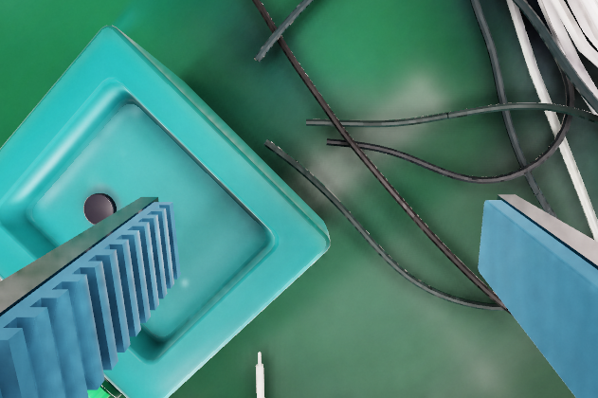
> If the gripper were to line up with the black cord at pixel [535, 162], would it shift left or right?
Right
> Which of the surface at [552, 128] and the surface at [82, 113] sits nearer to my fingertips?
The surface at [82, 113]
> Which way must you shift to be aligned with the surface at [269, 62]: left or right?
Left
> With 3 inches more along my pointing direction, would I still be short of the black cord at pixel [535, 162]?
Yes
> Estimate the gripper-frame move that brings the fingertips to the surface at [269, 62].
1.1 inches left, then 1.5 inches up, then 4.9 inches forward
